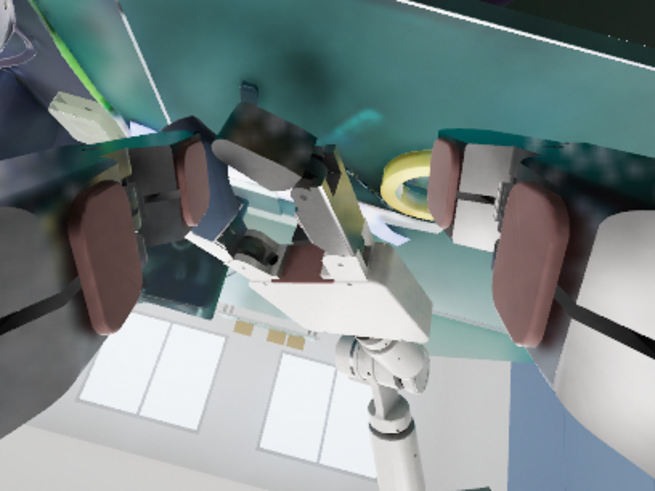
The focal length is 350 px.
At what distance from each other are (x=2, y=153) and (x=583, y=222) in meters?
0.449

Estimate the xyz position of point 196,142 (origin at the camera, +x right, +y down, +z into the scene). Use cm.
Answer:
(-5.1, -4.1, 12.5)

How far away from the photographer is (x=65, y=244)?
5.6cm

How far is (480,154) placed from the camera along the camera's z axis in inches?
4.17

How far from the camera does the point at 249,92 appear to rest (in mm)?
272

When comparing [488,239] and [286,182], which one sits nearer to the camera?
[488,239]

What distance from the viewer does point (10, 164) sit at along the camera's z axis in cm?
6.9

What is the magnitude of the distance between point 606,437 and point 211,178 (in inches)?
7.54

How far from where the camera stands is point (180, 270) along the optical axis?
1.463 feet

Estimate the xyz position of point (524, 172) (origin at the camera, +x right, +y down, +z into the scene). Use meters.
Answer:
(0.040, -0.016, 0.075)

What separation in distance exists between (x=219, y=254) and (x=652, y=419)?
303mm

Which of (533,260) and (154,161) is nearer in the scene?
(533,260)

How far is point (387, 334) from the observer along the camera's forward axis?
1.224ft

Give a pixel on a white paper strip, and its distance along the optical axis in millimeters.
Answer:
[374,217], 461 millimeters

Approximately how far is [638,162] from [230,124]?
173mm

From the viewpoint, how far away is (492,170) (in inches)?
4.18

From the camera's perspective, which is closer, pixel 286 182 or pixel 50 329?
pixel 50 329

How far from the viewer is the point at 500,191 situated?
0.351 feet
